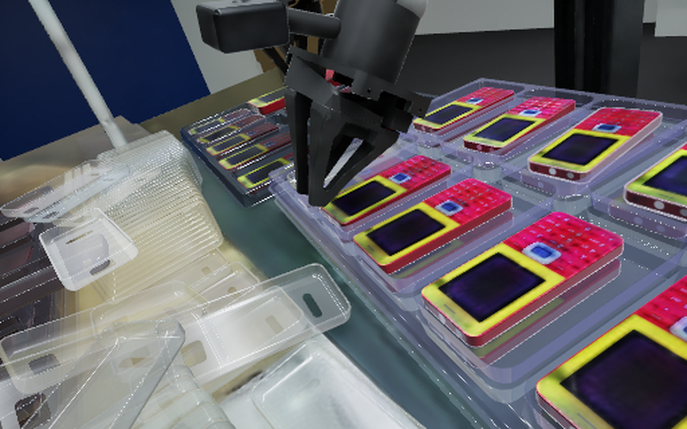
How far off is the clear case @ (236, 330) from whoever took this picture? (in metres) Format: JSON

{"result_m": 0.292}

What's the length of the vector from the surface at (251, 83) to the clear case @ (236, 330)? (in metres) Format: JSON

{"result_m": 1.393}

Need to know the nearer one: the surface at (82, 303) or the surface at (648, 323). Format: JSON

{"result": "surface at (648, 323)"}

